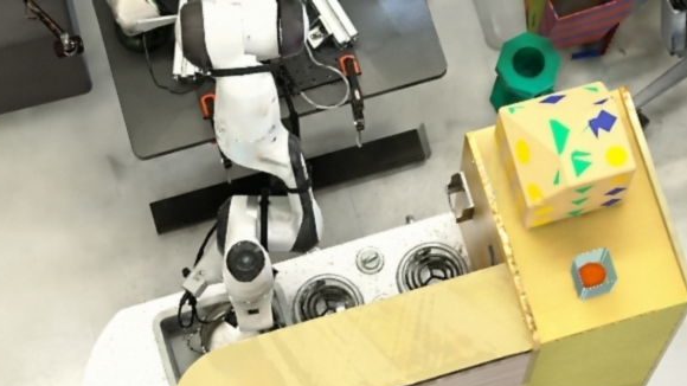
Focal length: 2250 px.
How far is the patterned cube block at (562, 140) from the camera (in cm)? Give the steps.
True size ≈ 20.5 cm
Edges: (549, 94), (583, 212)
Size in the image = sqrt((583 - 549)^2 + (212 - 94)^2) = 123 px
Depth = focal length * true size / size in the image = 2250 * 20.5 / 123 = 375.0 cm
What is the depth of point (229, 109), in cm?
368.6
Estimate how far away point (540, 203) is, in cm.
363.5
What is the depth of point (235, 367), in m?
3.760
